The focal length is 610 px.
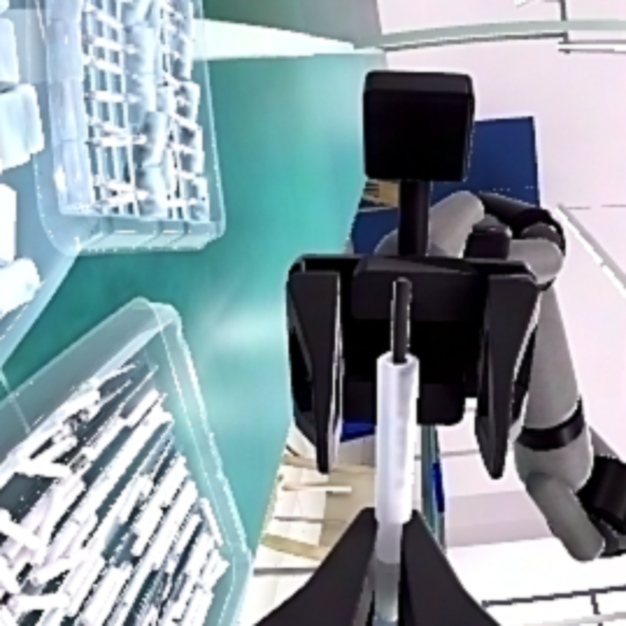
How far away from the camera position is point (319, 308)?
21.6 cm

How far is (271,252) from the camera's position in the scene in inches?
27.35

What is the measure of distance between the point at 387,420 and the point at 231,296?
0.467 meters

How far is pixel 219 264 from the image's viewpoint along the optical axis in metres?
0.527

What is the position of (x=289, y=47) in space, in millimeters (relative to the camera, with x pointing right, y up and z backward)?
(-46, 426, -922)

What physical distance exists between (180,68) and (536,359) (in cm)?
34.2

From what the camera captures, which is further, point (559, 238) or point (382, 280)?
point (559, 238)

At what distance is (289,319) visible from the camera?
0.232m

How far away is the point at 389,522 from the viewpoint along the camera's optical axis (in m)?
0.094

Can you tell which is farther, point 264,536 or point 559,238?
point 264,536

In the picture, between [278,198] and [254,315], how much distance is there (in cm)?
20.7

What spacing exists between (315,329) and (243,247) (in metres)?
0.401

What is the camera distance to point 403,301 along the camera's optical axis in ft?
0.268

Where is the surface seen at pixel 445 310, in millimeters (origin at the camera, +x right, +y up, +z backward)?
(51, 1, -233)

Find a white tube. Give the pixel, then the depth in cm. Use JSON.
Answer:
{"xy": [399, 434], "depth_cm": 8.8}

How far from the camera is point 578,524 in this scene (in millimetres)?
459

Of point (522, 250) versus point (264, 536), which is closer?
point (522, 250)

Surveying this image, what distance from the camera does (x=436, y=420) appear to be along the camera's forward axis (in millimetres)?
251
